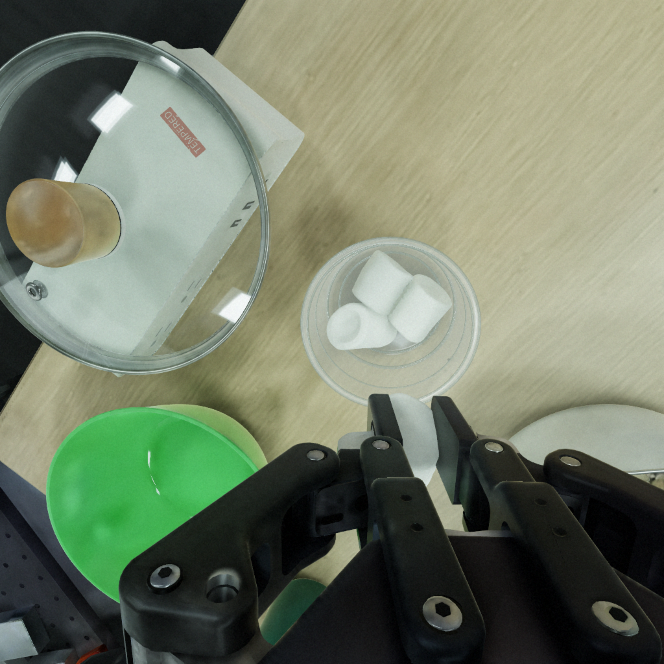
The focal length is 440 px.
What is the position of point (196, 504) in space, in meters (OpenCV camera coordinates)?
(-0.107, 0.136, 0.349)

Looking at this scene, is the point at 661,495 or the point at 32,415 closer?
the point at 661,495

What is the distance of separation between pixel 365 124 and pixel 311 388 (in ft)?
0.569

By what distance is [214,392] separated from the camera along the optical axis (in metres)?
0.324

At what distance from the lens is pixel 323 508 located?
112 mm

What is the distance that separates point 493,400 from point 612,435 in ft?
0.232

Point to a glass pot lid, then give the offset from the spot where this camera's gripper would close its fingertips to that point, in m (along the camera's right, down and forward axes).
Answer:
(94, 238), offset (-0.130, -0.072, 0.021)

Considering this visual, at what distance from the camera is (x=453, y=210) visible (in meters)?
0.266

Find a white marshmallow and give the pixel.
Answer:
(355, 331)

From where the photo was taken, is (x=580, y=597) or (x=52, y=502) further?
(x=52, y=502)

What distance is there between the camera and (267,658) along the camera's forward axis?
0.215 ft

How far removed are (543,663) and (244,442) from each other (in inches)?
8.98

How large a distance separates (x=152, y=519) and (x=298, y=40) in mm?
343

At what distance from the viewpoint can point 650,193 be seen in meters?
0.248

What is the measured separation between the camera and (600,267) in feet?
0.862

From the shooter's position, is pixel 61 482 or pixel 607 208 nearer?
pixel 607 208

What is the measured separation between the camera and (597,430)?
0.821 ft

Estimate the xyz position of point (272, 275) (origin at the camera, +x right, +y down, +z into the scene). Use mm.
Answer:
(-39, -37, 293)

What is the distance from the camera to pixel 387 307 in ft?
0.855
